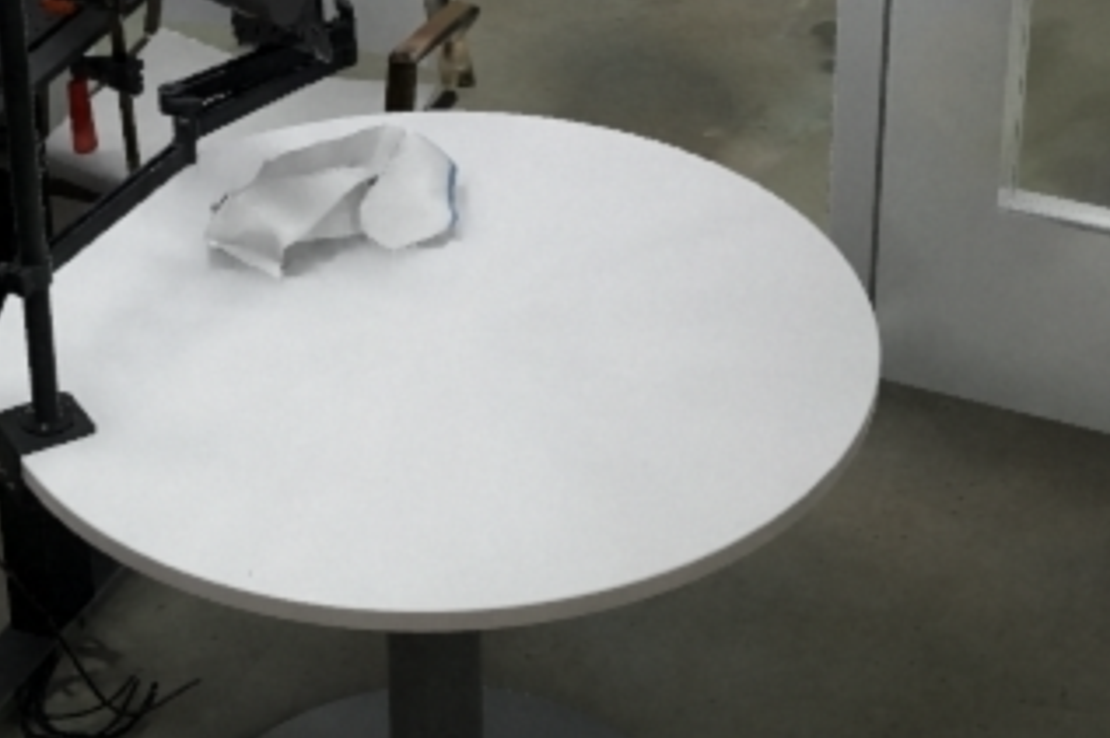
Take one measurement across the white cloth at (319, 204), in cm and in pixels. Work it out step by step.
Real size: about 29.0 cm
Edge pixels: (203, 233), (458, 170)
Size in the image = sqrt((458 - 203)^2 + (233 - 170)^2) = 263 px
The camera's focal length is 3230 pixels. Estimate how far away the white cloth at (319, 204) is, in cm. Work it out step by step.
Distance from the camera = focal length * real size / size in the image = 3230 * 29.0 / 263 = 356.2 cm
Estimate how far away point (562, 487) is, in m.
3.04
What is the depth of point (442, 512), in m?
3.01
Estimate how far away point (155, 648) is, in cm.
394.0
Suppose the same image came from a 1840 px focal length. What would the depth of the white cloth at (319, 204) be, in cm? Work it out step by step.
Distance from the camera = focal length * real size / size in the image = 1840 * 29.0 / 263 = 202.9 cm
